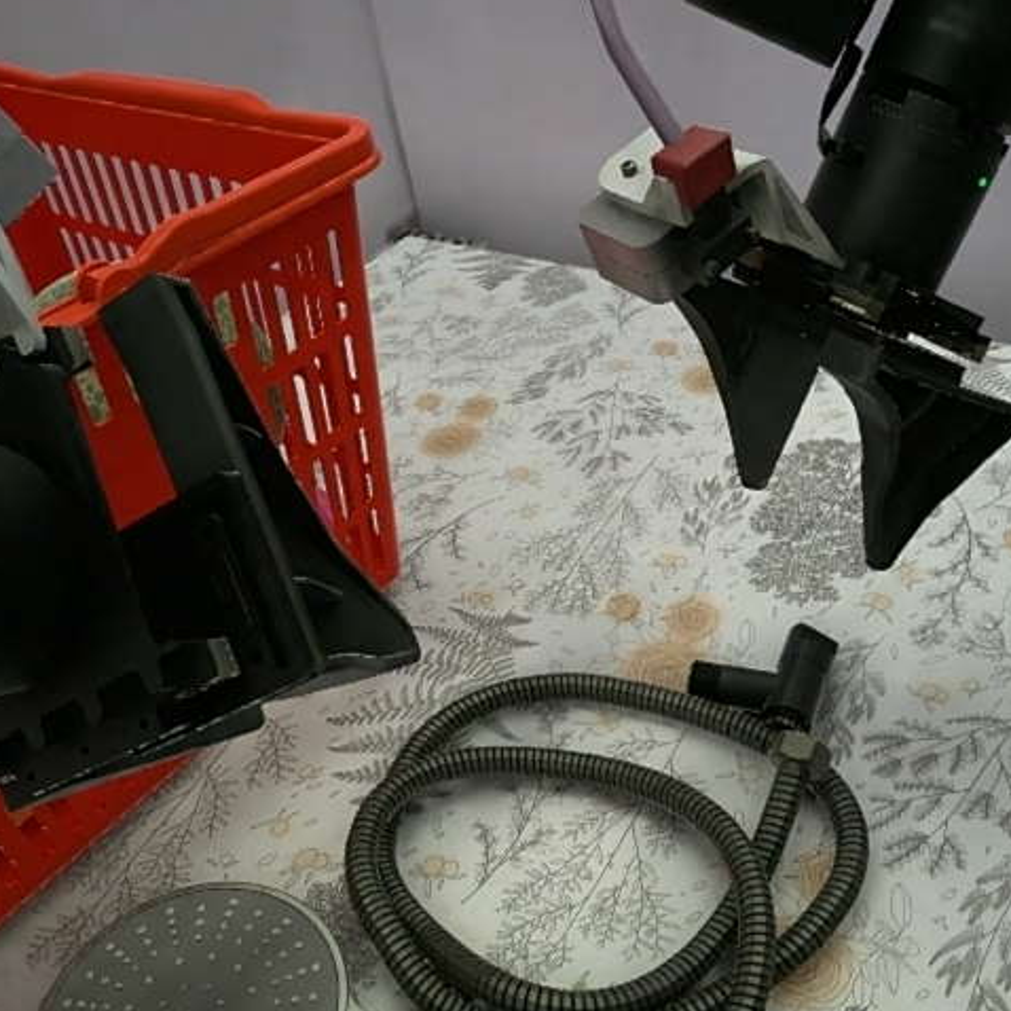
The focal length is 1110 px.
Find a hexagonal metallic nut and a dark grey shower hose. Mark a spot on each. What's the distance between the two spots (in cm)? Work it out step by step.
Hexagonal metallic nut: at (813, 751), depth: about 47.4 cm
Dark grey shower hose: at (381, 908), depth: about 45.0 cm
Difference across the image: about 18.9 cm
Depth difference = 47.4 - 45.0 = 2.4 cm
Distance = sqrt(difference across the image^2 + depth difference^2) = sqrt(18.9^2 + 2.4^2) = 19.1 cm
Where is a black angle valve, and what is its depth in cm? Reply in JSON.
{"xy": [775, 692], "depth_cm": 52.0}
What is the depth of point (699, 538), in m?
0.642
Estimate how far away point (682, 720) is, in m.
0.534
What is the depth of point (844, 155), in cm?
36.7
